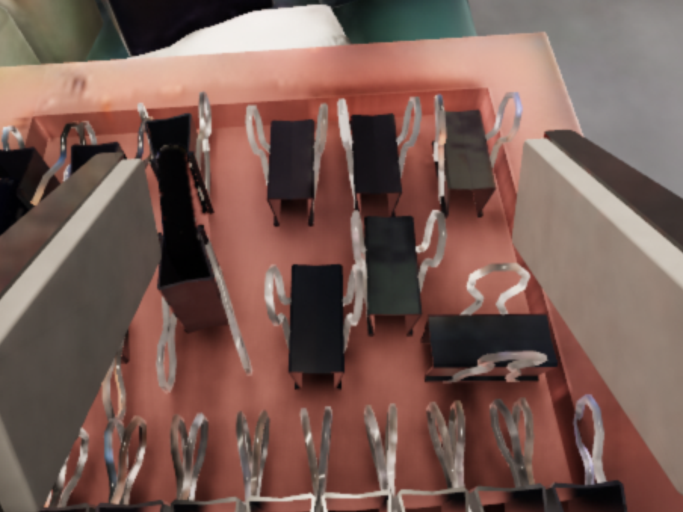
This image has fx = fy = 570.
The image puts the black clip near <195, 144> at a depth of 183 millimetres.
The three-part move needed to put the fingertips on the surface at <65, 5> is 145 millimetres left, 3 millimetres up and 270 millimetres forward.
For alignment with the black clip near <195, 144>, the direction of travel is left.
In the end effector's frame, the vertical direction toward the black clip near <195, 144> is down.
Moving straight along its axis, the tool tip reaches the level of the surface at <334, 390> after 46 millimetres.
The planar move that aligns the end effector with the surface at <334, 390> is 4 millimetres right and 80 millimetres down.
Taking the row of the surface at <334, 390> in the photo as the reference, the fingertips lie above it.
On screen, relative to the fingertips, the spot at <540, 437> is lower.
